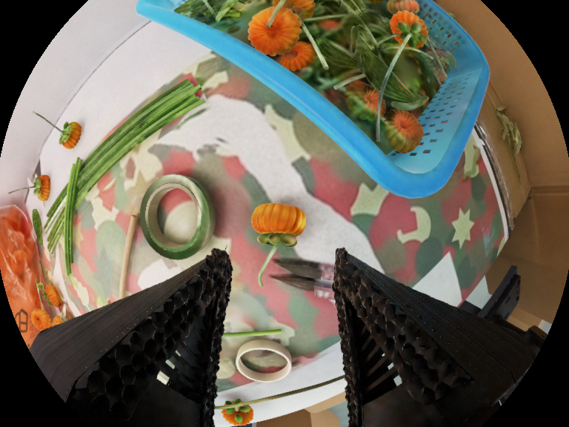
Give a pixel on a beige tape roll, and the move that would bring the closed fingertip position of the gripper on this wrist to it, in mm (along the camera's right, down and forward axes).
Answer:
(247, 373), offset (-34, 127, 57)

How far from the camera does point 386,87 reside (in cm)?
10.4

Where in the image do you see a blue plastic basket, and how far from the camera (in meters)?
(307,100), 0.075 meters

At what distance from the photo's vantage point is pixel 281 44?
3.51 inches

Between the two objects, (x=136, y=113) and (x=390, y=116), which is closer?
(x=390, y=116)

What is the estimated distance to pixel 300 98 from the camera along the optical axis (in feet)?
0.247

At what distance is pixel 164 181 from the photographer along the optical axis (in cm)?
12.6

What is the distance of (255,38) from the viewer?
8.8 centimetres

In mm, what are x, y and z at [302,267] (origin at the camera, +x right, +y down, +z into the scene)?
(13, 38, 138)

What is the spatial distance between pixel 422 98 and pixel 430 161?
0.169ft

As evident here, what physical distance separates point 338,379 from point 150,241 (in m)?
0.198

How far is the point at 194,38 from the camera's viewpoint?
2.93 inches

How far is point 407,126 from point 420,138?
0.47 inches

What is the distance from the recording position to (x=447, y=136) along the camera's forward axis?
85 mm

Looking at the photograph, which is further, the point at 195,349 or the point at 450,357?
the point at 195,349

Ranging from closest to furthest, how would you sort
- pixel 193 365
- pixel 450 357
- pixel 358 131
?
1. pixel 450 357
2. pixel 193 365
3. pixel 358 131

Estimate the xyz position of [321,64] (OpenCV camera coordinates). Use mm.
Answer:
(24, -97, 103)

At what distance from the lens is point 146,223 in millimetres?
127

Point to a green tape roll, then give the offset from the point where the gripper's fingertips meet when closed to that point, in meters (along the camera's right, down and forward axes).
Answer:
(152,196), offset (-0.096, -0.034, 0.041)

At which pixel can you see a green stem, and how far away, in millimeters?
(187, 93), 129 millimeters

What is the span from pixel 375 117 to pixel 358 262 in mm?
94
